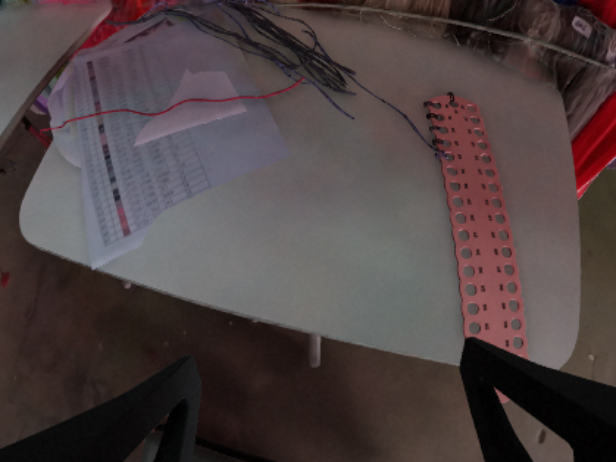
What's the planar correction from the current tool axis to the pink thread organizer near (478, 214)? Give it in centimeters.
right 14.5 centimeters, down 1.0 centimeters
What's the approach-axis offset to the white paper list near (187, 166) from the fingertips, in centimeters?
23.9 centimeters
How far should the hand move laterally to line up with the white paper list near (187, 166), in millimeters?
left 118 millimeters
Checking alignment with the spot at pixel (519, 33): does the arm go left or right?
right
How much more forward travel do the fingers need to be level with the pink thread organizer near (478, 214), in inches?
7.7 inches
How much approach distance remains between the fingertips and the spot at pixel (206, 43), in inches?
14.1 inches
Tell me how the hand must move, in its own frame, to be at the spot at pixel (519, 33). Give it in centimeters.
right 23.5 centimeters, up 17.9 centimeters, forward 29.3 centimeters
